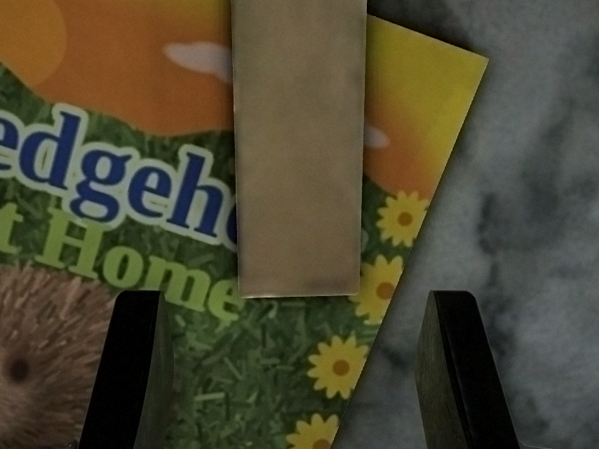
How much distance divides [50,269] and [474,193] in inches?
3.85

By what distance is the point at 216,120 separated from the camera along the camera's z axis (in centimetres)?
14.6

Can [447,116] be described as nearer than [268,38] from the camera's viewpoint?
No

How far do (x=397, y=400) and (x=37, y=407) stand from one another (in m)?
0.087

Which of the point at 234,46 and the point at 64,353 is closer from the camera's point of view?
the point at 234,46

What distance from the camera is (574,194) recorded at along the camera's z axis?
16.3 centimetres

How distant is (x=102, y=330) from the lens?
15.9cm

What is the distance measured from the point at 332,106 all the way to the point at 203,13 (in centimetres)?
3.4

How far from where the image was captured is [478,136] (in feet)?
0.520

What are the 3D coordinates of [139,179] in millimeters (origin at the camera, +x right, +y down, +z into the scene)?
(-35, -10, 149)

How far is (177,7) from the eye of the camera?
140 millimetres

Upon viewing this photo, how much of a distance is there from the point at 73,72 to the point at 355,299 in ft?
0.258

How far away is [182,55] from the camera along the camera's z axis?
0.467 feet

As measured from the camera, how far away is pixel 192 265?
15.5cm

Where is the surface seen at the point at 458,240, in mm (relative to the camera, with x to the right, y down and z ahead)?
(37, 4, 165)

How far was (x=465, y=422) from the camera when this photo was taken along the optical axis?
92 mm
